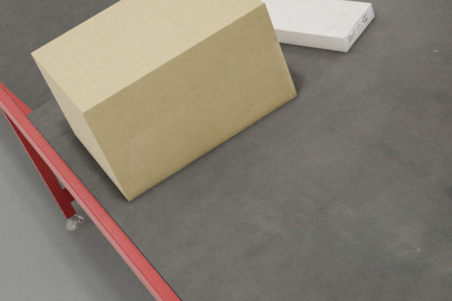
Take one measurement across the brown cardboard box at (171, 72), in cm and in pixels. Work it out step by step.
Real span ≈ 55.7 cm
Opposite edges: (73, 131), (269, 15)
Span in the image = √((269 - 73)² + (131 - 15)²) = 228 px
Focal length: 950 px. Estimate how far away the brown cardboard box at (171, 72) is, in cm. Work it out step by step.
Distance from the camera = focal length · real span / span in the image = 950 · 55.7 / 228 = 232.1 cm
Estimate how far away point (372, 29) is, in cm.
241.3
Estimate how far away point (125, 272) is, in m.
3.250
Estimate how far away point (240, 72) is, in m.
2.207
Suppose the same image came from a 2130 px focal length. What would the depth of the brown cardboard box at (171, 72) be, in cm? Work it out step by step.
Distance from the camera = focal length · real span / span in the image = 2130 · 55.7 / 228 = 520.4 cm
